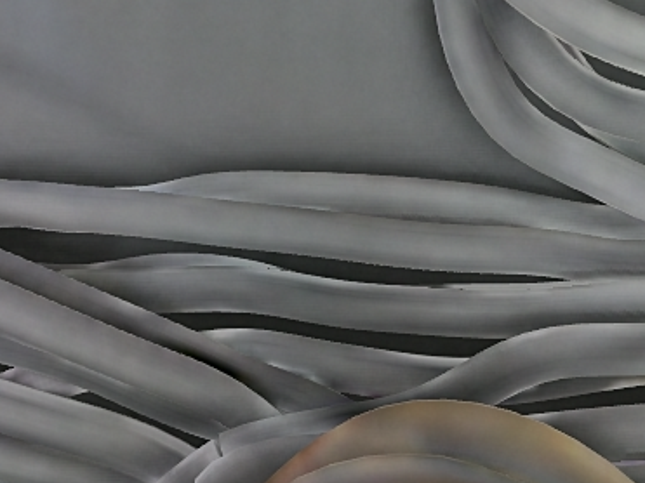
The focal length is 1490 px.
What's the distance from my viewpoint to point (325, 221) (centimetres)? -> 10.8
What's the camera's distance to point (505, 131) (centimetres)? -> 10.2
which one is more distant point (405, 438) or point (551, 160) -> point (551, 160)
Is point (289, 449) less than 20 centimetres from the camera? (Y/N) -> Y
Can you tell how far point (551, 296) is from the camera (centimetres)? -> 10.3
Compute the depth of point (405, 282) in camera coordinates. Measure in centimetres. -> 11.8
